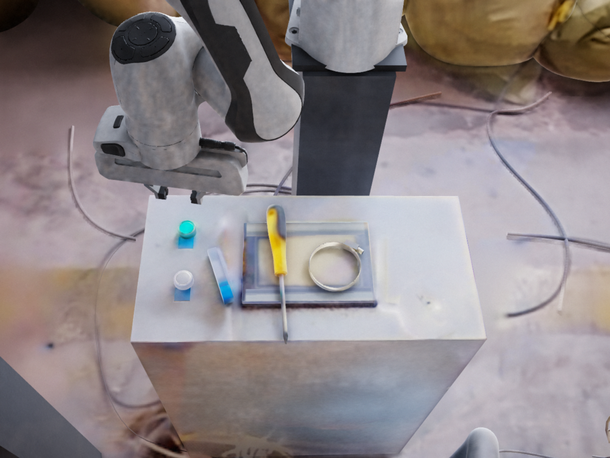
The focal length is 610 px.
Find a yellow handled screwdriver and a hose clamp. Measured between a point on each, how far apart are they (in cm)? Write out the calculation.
Yellow handled screwdriver: pixel (275, 224), depth ≈ 93.6 cm
Hose clamp: pixel (347, 246), depth ≈ 93.9 cm
Gap in the image plane ≈ 11.6 cm
Depth gap = 93.9 − 93.6 = 0.3 cm
Distance = √(gap in the image plane² + depth gap²) = √(11.6² + 0.3²) = 11.6 cm
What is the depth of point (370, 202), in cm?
101.1
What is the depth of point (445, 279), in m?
0.938
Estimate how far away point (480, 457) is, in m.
0.937
